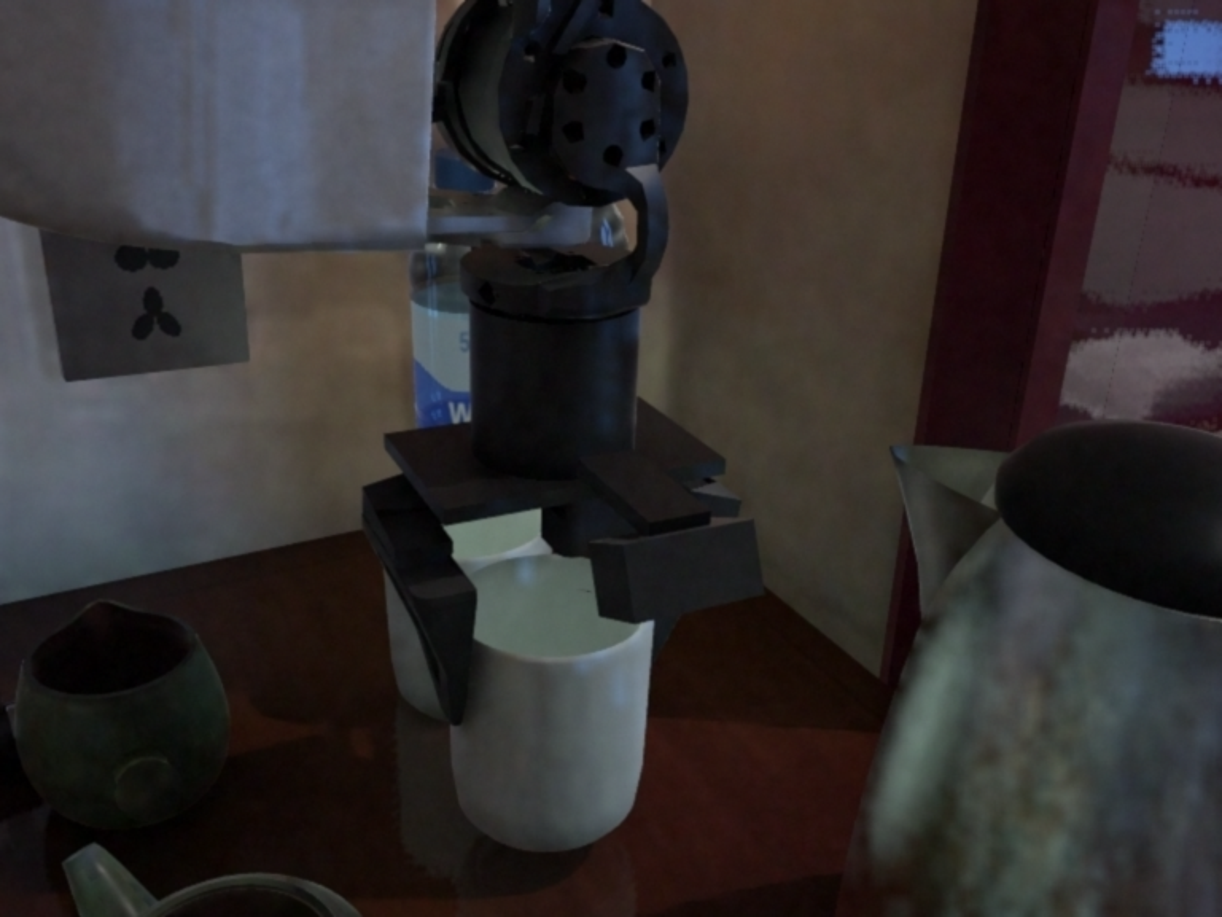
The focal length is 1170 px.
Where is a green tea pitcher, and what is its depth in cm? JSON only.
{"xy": [83, 749], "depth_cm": 44.1}
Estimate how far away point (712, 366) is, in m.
0.67
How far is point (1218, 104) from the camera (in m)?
0.46
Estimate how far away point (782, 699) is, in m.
0.56
